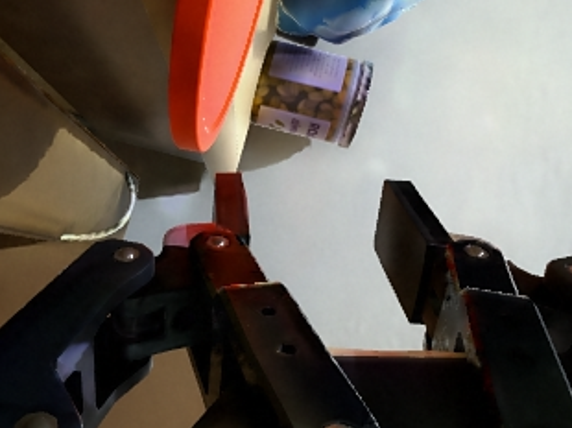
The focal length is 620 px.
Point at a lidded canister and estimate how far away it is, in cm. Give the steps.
Pixel: (310, 82)
Endpoints: (300, 136), (321, 51)
Size in pixels = √((321 - 300)² + (136 - 51)²) = 88 px
True size ≈ 8.2 cm
Depth = focal length × true size / size in pixels = 620 × 8.2 / 88 = 57.8 cm
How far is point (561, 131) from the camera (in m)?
0.65
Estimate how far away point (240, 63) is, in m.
0.29
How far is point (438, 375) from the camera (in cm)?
9.6
